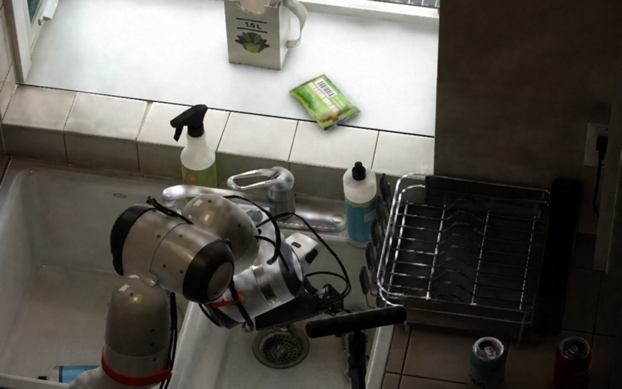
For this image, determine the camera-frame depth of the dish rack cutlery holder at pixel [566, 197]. 4.30m.
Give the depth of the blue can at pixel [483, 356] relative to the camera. 4.04m.
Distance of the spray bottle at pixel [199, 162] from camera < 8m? Yes.
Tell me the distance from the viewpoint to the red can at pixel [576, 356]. 4.04m.
